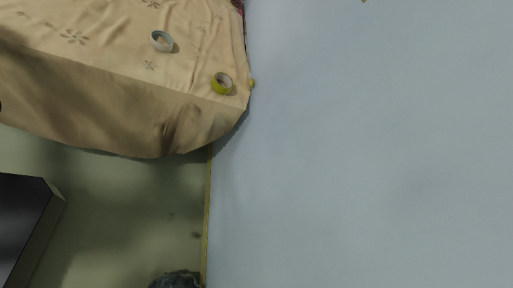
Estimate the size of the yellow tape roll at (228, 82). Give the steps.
Real size ≈ 8.9 cm
Edge pixels: (214, 75), (229, 90)
Size in pixels = √((229 - 214)² + (90 - 75)²) = 21 px
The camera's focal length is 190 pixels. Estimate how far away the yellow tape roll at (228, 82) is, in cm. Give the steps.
Distance from the camera = focal length · real size / size in pixels = 190 · 8.9 / 21 = 80.5 cm
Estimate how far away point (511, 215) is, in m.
0.22
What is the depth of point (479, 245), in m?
0.24
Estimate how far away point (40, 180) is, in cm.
81.1
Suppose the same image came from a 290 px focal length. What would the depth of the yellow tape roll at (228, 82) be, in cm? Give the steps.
Distance from the camera = focal length · real size / size in pixels = 290 · 8.9 / 21 = 122.9 cm
